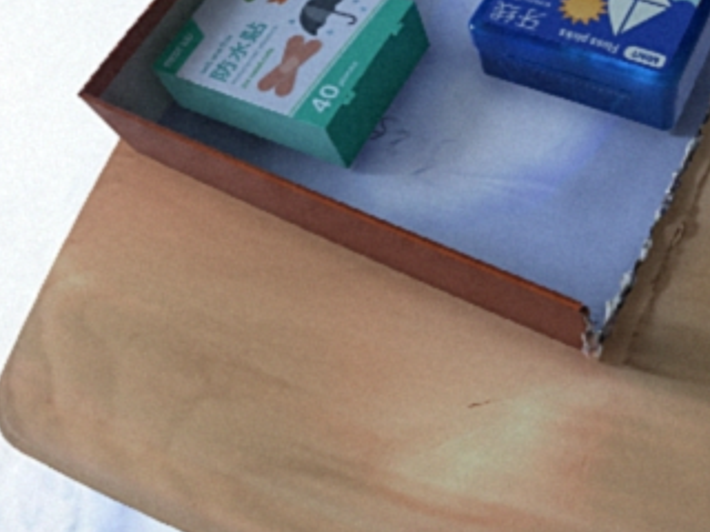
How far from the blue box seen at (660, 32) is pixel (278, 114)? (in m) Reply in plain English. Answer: Straight line: 0.146 m.
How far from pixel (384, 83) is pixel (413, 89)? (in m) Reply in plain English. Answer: Straight line: 0.017 m.
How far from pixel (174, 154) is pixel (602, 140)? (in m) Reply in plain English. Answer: Straight line: 0.167 m.
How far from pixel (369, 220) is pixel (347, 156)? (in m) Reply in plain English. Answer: Straight line: 0.071 m.
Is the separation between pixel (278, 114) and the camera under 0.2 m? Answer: Nope.
